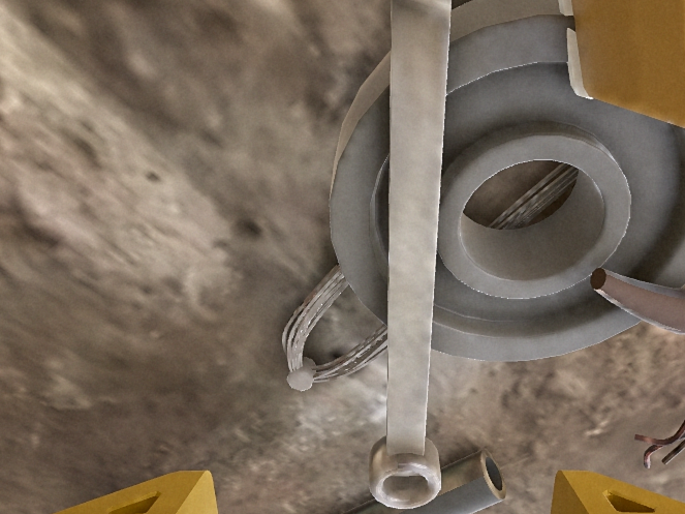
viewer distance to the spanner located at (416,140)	0.16 meters
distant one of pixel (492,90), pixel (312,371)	pixel (312,371)
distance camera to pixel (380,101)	0.17 meters
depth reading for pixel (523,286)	0.20 meters
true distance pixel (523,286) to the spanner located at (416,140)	0.07 meters
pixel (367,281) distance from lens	0.20 meters
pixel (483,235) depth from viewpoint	0.22 meters
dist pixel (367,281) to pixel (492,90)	0.07 meters
